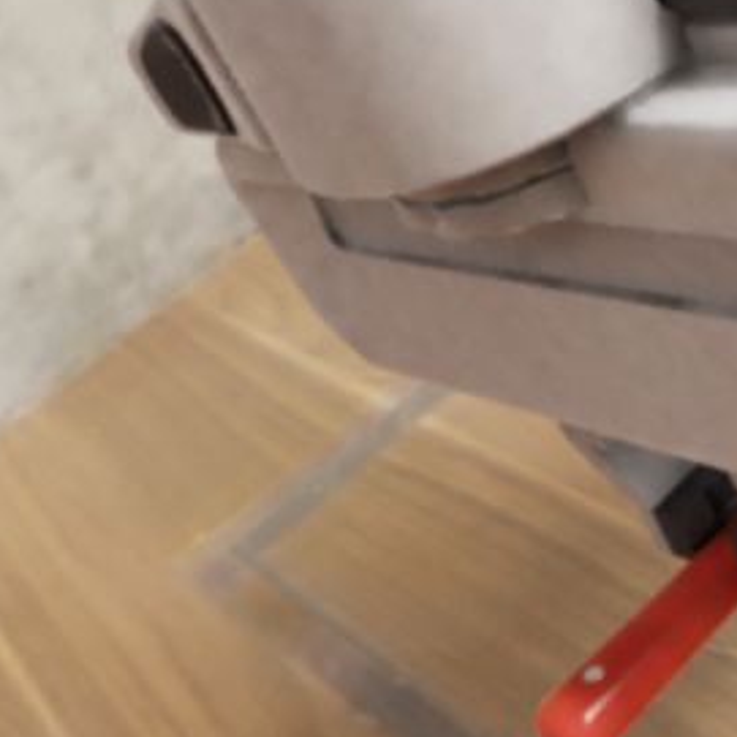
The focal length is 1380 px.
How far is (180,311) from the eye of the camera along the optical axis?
0.71 meters

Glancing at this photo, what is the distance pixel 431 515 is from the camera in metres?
0.48

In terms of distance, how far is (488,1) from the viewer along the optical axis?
0.614 feet

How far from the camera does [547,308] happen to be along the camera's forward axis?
24.7 centimetres

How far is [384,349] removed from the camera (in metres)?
0.32

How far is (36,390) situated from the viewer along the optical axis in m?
0.71

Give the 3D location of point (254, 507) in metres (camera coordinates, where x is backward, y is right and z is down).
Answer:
(-0.537, -0.043, 0.054)

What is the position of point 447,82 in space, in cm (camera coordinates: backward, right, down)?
(-19.4, 1.1, -3.9)

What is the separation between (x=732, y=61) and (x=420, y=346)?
0.12 meters

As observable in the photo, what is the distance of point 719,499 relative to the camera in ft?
0.94

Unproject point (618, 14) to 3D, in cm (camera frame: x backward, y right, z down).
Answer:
(-19.1, 3.5, -4.9)

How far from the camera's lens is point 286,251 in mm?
316

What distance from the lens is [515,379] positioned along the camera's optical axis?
0.28 meters
